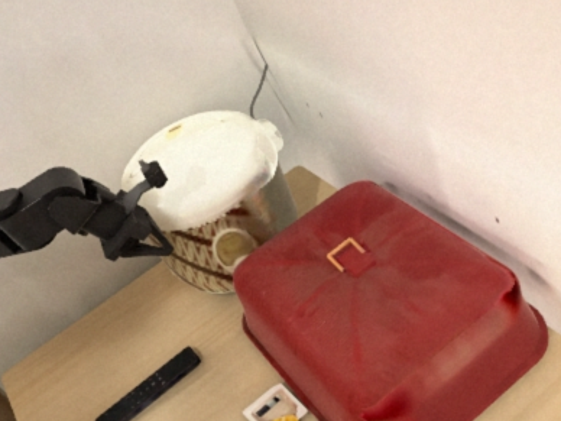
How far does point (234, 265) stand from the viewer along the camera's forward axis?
1.14m

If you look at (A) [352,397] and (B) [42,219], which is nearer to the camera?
(A) [352,397]

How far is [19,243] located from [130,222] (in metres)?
0.14

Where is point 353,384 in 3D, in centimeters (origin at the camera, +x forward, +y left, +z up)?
(83.1, -9.1, -21.7)

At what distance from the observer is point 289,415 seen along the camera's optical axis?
96.5 cm

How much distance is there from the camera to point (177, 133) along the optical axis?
46.93 inches

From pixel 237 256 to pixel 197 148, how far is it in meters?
0.19

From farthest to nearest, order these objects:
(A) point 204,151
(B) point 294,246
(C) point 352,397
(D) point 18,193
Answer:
(A) point 204,151 → (B) point 294,246 → (D) point 18,193 → (C) point 352,397

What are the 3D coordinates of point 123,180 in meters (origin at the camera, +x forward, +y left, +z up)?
(1.175, 0.264, 0.051)

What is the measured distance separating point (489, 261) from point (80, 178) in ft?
1.85

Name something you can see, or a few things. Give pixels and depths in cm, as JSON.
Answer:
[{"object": "red container", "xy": [353, 278], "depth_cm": 94.8}, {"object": "black remote control", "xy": [165, 376], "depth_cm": 112.0}]

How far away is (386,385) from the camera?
2.696 ft

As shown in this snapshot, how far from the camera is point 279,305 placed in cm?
97.0

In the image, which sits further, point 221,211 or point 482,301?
point 221,211

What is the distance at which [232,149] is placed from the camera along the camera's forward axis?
1105 mm

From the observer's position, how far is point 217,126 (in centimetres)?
116.5

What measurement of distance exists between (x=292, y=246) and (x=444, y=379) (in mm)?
319

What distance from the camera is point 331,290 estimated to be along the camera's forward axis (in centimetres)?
94.4
